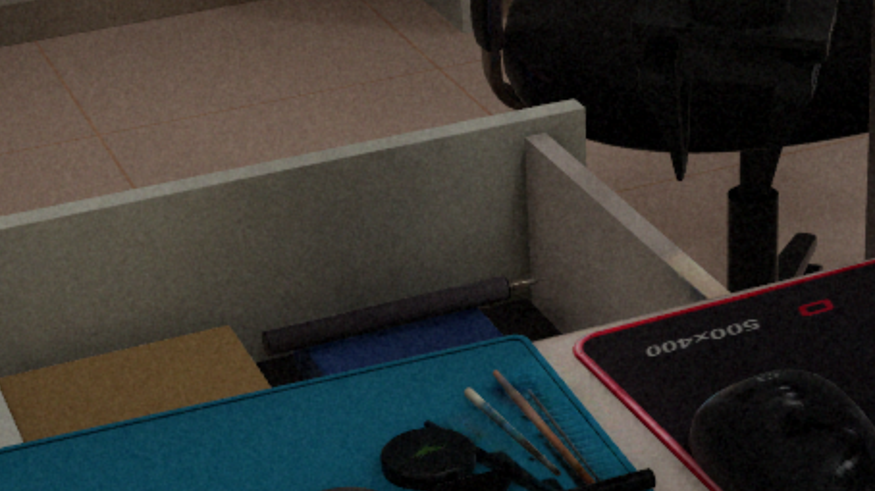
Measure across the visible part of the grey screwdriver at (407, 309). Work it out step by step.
Actual size ≈ 18.2 cm
Opposite edges: (262, 344), (527, 282)
Size in the image = sqrt((527 - 262)^2 + (344 - 282)^2) = 272 px
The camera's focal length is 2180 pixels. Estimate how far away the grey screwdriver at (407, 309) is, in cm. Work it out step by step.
Distance = focal length * actual size / size in the image = 2180 * 18.2 / 272 = 145.9 cm
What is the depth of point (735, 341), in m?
1.10
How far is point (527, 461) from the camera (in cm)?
100.8
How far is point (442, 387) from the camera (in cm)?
107.1
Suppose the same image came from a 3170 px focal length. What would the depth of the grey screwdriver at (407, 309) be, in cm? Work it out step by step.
Distance = focal length * actual size / size in the image = 3170 * 18.2 / 272 = 212.1 cm
